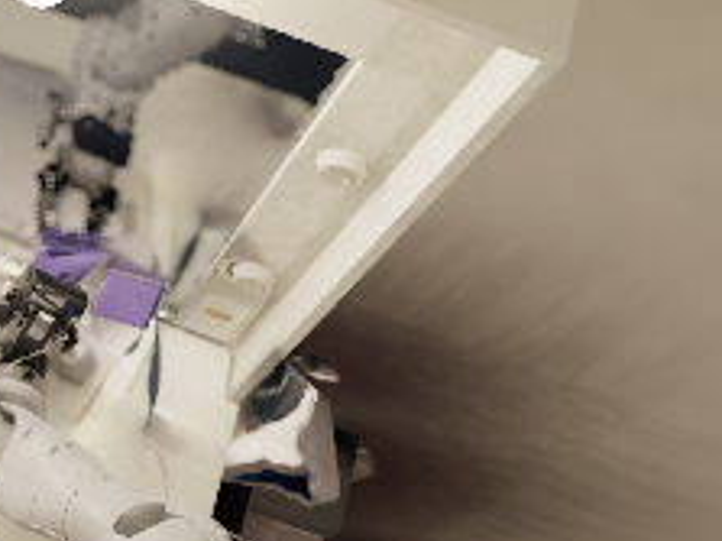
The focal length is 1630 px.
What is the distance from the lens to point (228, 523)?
2.114 metres

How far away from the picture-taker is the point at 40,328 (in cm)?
185.3

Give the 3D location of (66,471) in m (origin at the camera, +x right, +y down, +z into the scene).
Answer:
(-0.295, 0.203, 1.625)

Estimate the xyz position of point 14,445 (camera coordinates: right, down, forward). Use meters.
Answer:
(-0.360, 0.184, 1.679)

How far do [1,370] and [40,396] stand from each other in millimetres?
52

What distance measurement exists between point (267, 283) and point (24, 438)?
0.330 meters

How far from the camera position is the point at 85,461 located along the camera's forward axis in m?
1.643

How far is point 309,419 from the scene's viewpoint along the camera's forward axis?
2046 mm

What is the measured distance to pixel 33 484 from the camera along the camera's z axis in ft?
5.370

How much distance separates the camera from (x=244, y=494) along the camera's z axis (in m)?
2.138

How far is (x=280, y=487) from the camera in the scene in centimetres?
208.2

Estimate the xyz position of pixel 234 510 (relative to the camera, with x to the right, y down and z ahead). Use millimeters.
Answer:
(-163, 312, 2124)

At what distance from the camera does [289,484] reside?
2.065m

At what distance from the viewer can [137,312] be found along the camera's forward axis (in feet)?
6.416
